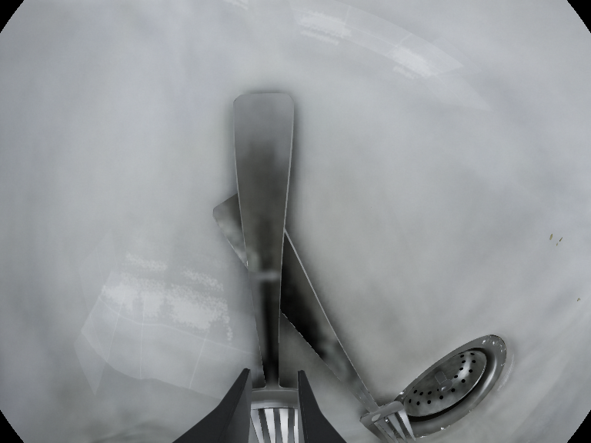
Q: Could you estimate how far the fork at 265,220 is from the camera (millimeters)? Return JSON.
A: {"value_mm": 80}
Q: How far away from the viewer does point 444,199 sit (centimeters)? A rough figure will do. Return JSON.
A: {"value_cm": 9}
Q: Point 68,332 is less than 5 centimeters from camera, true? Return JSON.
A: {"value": false}
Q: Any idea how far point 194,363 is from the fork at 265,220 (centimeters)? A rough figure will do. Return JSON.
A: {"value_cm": 8}
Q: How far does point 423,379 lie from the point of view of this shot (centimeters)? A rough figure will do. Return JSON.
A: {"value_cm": 15}
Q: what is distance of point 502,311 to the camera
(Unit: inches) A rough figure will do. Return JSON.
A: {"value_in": 4}
